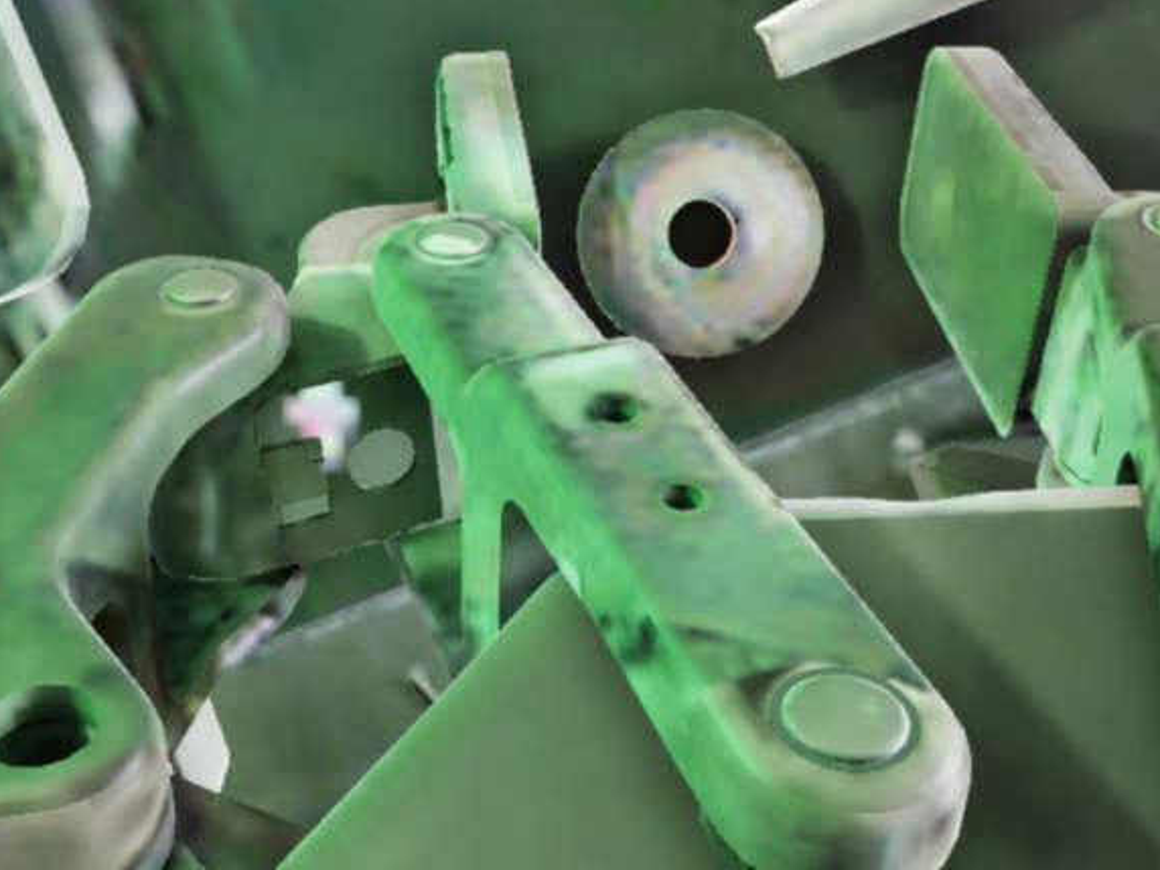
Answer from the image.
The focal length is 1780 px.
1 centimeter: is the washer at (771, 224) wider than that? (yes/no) Yes
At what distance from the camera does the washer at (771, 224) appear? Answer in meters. 0.178
